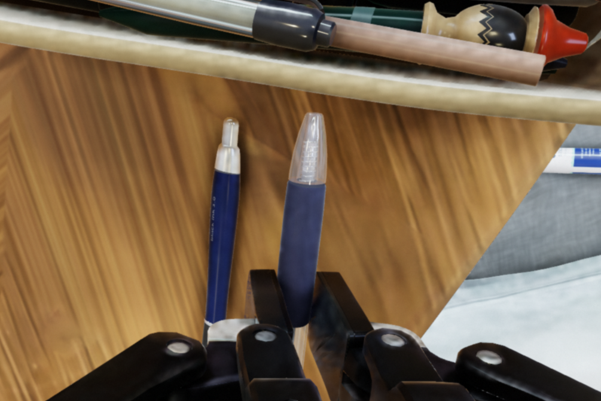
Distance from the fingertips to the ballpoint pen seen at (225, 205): 8.4 cm.
